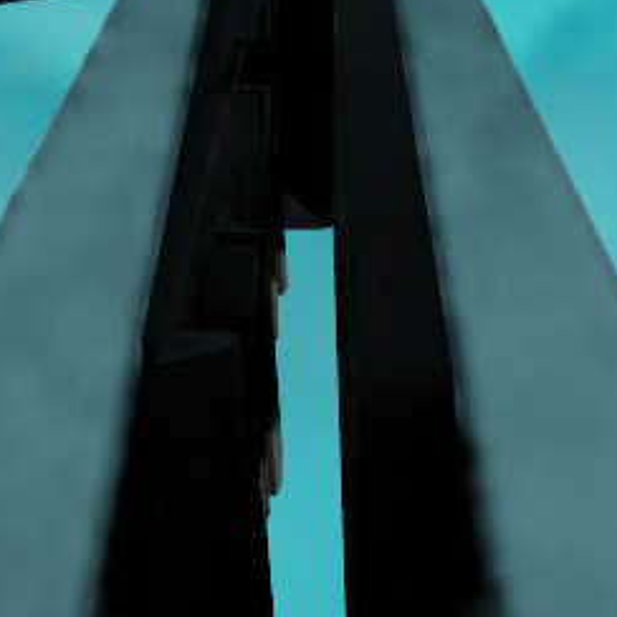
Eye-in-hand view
Query: Q: distance between the surface at x=580, y=34 and the surface at x=557, y=494?
(A) 21.4 centimeters
(B) 44.1 centimeters
(C) 10.3 centimeters
(D) 5.0 centimeters
Result: C
Query: please estimate depth for the surface at x=276, y=264
(A) 8.0 centimeters
(B) 4.6 centimeters
Result: A
Query: Find the depth of the surface at x=557, y=494.
(A) 0.4 centimeters
(B) 0.8 centimeters
(C) 3.6 centimeters
(D) 1.7 centimeters
Result: C
Query: I'd like to know the distance between the surface at x=304, y=261 and the surface at x=317, y=135.
(A) 4.3 centimeters
(B) 9.4 centimeters
Result: A
Query: distance from the surface at x=380, y=163 to the surface at x=276, y=264?
(A) 5.2 centimeters
(B) 1.3 centimeters
(C) 2.7 centimeters
Result: C
Query: How much further from the camera does the surface at x=304, y=261 appear to be than the surface at x=380, y=163?
(A) 7.3 centimeters
(B) 4.9 centimeters
Result: A
Query: Which of the surface at x=317, y=135 or the surface at x=580, y=34 is the shorter distance from the camera?
(A) the surface at x=580, y=34
(B) the surface at x=317, y=135
Result: B
